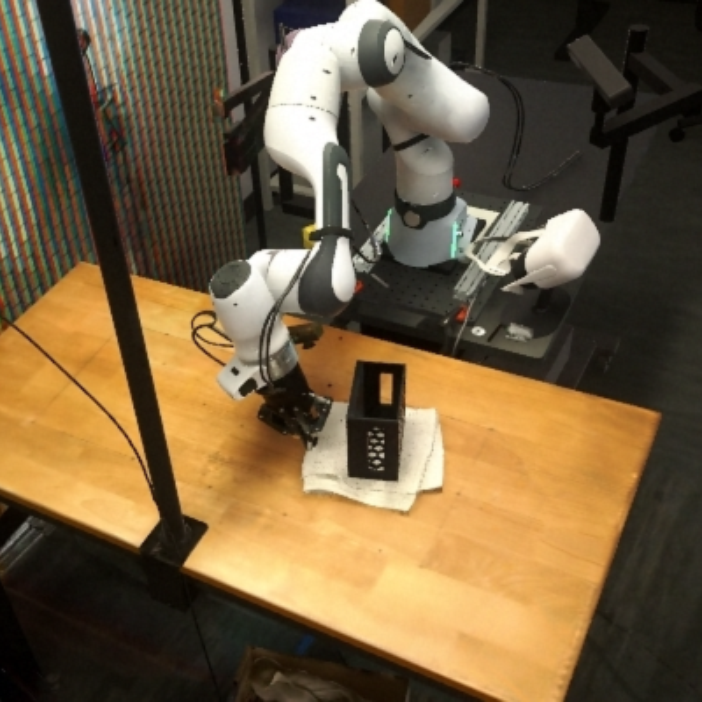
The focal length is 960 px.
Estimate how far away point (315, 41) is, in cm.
153.6
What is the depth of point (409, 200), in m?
1.920
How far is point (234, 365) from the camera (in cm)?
148.1
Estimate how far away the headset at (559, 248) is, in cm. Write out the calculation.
Physical size ≈ 20.9 cm
Edge pixels: (488, 271), (600, 236)
Size in the image = √((600 − 488)² + (271 − 236)²) = 117 px
Depth = focal length × physical size ÷ size in the image = 960 × 20.9 ÷ 117 = 171.5 cm
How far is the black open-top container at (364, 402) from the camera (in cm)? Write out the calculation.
Physical size ≈ 18.6 cm
Edge pixels: (370, 479), (380, 361)
Size in the image = √((380 − 370)² + (479 − 361)²) = 118 px
Depth = focal length × physical size ÷ size in the image = 960 × 18.6 ÷ 118 = 151.3 cm
